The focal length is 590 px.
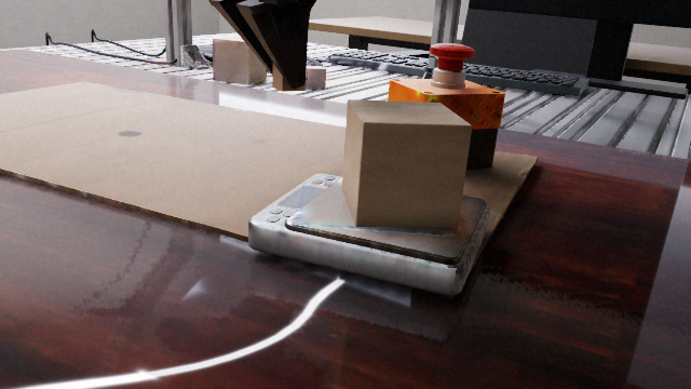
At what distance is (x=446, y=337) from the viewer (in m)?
0.28

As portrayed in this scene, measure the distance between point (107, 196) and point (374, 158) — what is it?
7.96 inches

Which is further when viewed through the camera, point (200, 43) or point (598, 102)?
point (200, 43)

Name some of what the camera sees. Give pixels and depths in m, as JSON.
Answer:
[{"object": "digital scale", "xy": [430, 256], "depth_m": 0.304}, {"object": "large wooden block", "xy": [410, 155], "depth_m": 0.319}, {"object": "black keyboard", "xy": [519, 81], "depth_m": 0.953}]

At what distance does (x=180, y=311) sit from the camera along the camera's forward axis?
282 millimetres

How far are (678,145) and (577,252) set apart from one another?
389mm

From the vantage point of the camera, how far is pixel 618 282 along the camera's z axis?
13.60 inches

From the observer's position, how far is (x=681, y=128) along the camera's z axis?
2.532ft

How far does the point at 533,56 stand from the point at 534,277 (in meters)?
1.58

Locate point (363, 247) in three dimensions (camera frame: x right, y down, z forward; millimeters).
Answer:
(9, 28, 317)

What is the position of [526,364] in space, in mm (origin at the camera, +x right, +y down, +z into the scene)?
(80, 76, 265)

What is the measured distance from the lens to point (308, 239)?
1.072 feet

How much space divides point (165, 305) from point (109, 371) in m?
0.06

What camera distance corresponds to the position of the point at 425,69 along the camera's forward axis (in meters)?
0.90

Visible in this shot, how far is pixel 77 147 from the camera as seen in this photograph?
0.51m

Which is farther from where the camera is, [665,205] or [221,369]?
[665,205]

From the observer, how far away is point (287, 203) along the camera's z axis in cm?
36.7

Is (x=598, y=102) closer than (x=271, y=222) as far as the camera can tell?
No
